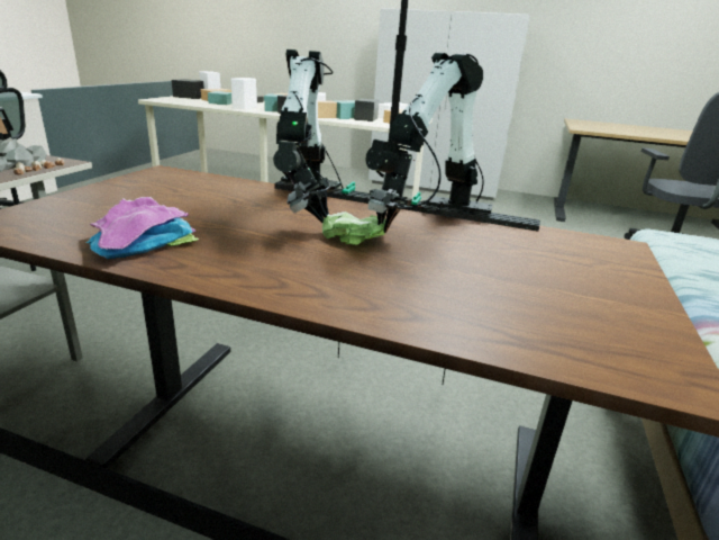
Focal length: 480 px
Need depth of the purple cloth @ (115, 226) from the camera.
108cm or so.
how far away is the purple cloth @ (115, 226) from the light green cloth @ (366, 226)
approx 59cm
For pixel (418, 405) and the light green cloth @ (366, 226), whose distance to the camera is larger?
Pixel (418, 405) is deeper.
